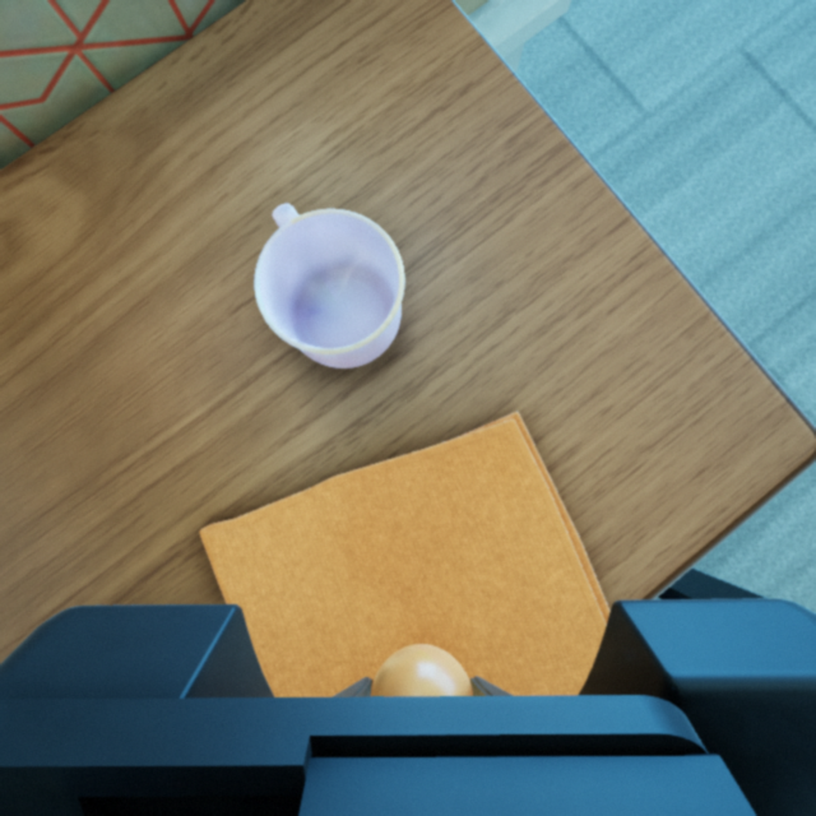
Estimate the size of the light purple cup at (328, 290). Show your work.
Actual span ≈ 5.6 cm
Edges: (320, 363), (338, 209)
Apparent span = sqrt((338 - 320)^2 + (363 - 209)^2) = 155 px
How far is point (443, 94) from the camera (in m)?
0.216
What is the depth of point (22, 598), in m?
0.193
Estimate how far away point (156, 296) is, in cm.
20.7
